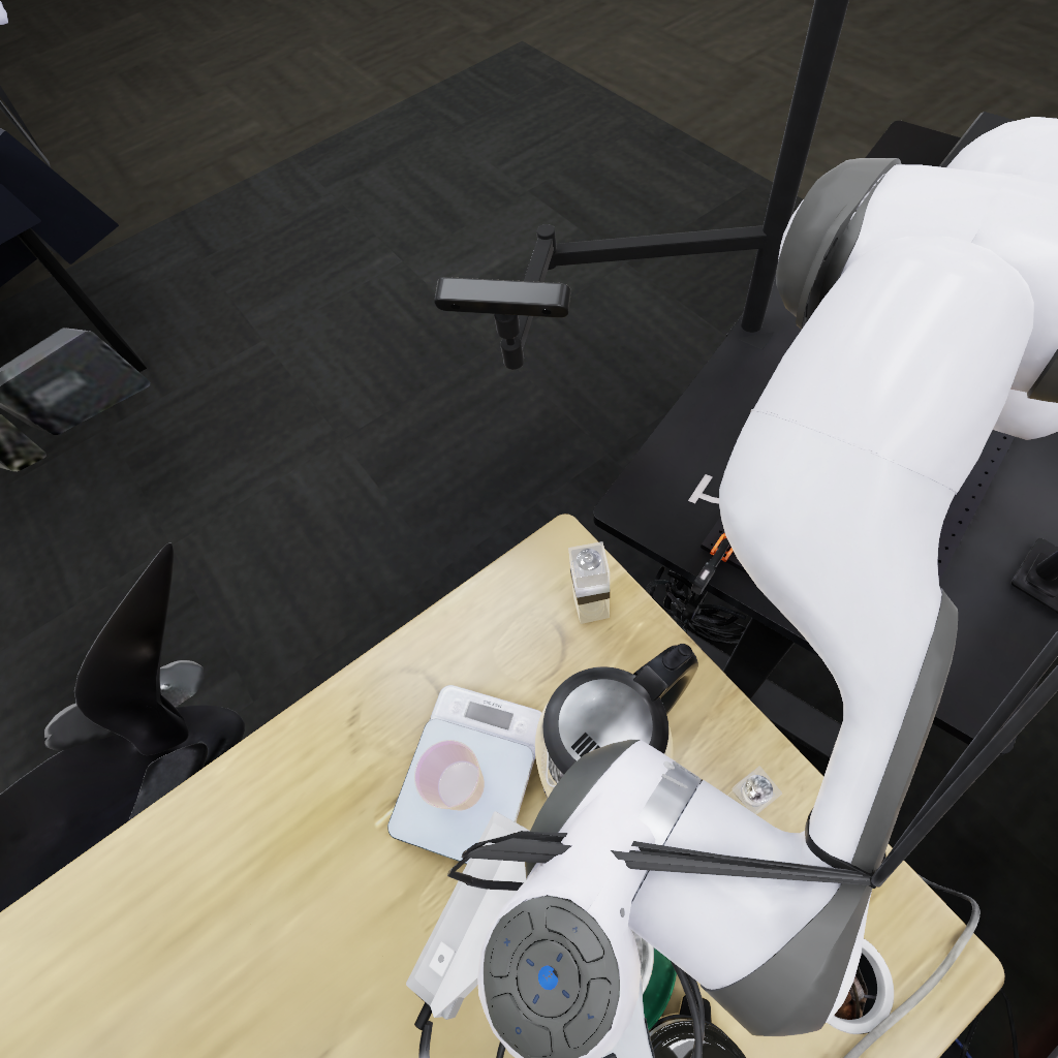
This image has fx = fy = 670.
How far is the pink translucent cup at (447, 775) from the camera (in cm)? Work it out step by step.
True size ≈ 8.1 cm
Opposite edges: (436, 742), (459, 810)
Apparent size = sqrt((459 - 436)^2 + (810 - 742)^2) = 72 px
Distance = focal length * true size / apparent size = 670 * 8.1 / 72 = 75.4 cm
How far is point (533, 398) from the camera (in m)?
2.196
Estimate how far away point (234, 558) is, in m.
2.010
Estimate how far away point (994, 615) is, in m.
0.933
